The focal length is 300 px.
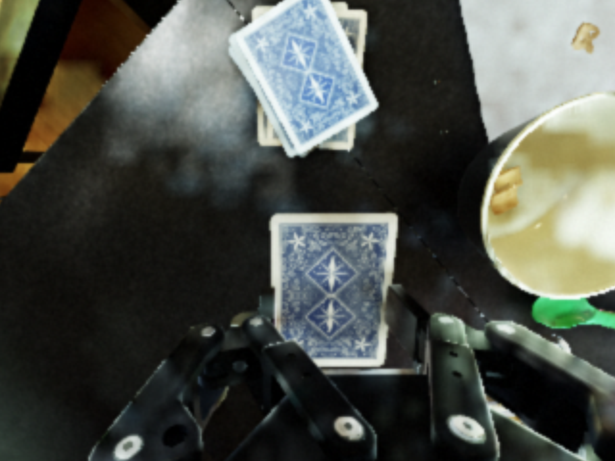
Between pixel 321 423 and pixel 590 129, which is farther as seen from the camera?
pixel 590 129

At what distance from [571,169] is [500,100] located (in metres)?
0.069

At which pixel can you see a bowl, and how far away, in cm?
(575,183), 23.4 cm

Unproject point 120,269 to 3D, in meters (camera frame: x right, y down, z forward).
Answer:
(-0.161, 0.033, 0.227)

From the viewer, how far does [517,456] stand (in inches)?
2.76

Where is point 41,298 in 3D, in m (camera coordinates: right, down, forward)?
(-0.233, 0.059, 0.225)

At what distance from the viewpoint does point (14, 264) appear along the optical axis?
0.216 m

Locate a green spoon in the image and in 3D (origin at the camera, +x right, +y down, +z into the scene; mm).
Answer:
(562, 312), at (203, 68, 273)

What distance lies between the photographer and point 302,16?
0.197 meters

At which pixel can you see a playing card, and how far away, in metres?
(308, 269), 0.156 metres

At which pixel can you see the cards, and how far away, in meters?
[354, 37], 0.208 meters

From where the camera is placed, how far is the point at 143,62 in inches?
7.81

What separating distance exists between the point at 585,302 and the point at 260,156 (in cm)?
28.4

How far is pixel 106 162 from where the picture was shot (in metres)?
0.209

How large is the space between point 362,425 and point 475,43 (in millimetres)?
245

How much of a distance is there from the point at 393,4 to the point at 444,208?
14.7 centimetres

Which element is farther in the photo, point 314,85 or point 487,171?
point 314,85

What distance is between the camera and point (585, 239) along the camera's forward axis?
0.740 ft

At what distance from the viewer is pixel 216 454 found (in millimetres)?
275

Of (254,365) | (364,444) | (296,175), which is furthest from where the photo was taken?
(296,175)

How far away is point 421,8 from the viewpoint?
0.214 meters
